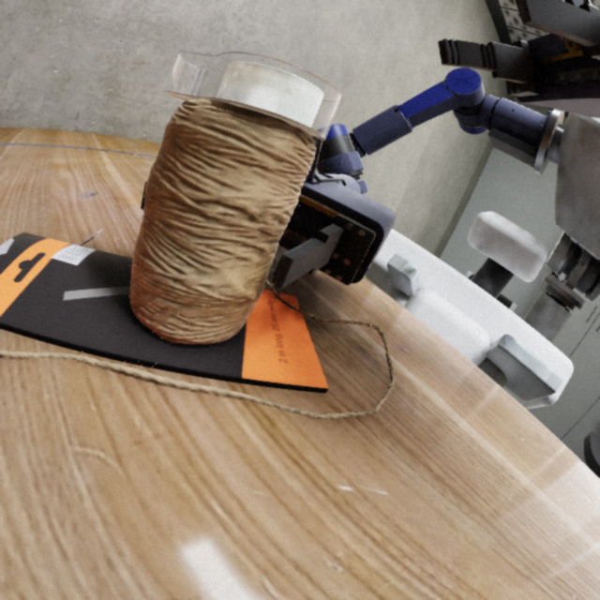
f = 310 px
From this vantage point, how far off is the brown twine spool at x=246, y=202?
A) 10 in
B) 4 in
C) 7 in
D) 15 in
B
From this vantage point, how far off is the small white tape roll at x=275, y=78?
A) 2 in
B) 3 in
B
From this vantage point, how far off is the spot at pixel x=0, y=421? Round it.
3 in
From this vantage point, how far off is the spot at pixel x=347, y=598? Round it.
3 in
